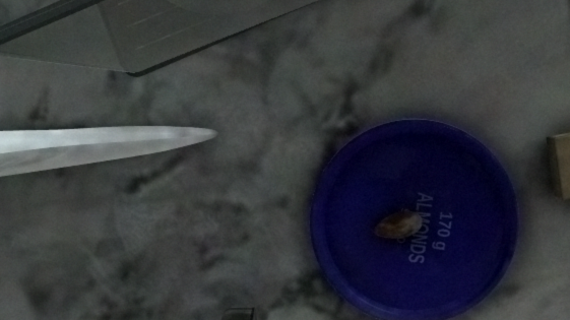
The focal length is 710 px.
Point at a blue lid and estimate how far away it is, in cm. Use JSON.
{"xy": [430, 184], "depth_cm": 29.5}
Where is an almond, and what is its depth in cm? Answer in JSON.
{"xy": [399, 225], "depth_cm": 29.1}
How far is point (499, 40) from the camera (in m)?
0.287
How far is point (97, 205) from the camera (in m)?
0.317
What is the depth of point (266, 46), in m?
0.297
